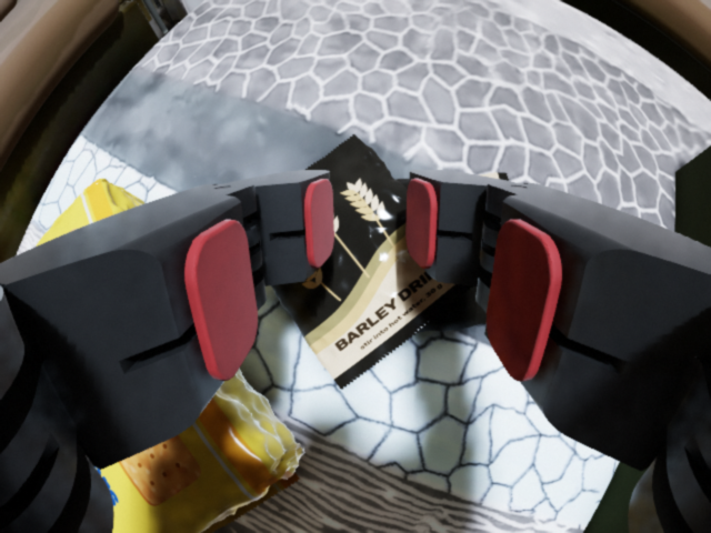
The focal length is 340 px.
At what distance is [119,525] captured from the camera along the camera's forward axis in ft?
0.390

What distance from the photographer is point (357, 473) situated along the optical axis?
18.0cm

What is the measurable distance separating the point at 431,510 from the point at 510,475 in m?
0.054

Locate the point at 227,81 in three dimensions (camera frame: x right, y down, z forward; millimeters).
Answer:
(-112, -162, 257)

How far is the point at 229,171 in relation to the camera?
0.233m

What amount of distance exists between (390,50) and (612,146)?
21.3cm

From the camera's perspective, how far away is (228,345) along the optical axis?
0.072 m

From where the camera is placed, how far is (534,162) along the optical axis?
22.6 centimetres

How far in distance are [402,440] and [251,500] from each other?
95mm

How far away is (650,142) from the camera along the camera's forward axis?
23.1 centimetres

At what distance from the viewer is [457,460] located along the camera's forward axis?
0.180 m

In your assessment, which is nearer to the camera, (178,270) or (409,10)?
(178,270)

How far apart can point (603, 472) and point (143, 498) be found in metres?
0.289

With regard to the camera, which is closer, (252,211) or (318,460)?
(252,211)

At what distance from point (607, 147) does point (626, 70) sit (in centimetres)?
14.5

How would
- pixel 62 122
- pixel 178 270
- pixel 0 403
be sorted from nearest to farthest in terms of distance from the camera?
pixel 0 403, pixel 178 270, pixel 62 122

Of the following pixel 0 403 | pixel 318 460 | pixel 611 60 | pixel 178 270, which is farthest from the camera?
pixel 611 60

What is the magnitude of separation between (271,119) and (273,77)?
4.8cm

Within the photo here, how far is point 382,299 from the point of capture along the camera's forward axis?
18.4 centimetres

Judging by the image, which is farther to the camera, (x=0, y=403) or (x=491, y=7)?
(x=491, y=7)

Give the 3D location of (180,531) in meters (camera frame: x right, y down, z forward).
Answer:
(-0.087, 0.132, 0.120)

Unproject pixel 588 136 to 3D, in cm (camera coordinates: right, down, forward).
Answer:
(19.8, -11.1, 23.2)

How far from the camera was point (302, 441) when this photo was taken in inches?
7.34
